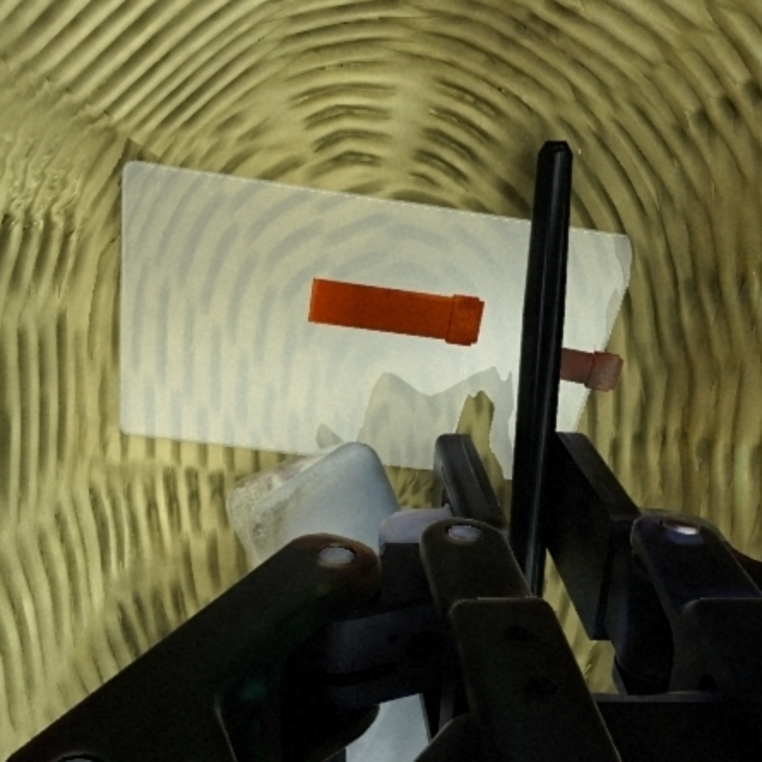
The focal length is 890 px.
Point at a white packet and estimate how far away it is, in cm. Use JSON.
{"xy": [211, 312], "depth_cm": 15.9}
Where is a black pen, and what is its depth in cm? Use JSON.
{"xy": [541, 416], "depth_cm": 15.9}
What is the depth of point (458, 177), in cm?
16.0
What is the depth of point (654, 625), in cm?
12.6
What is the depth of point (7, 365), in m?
0.14
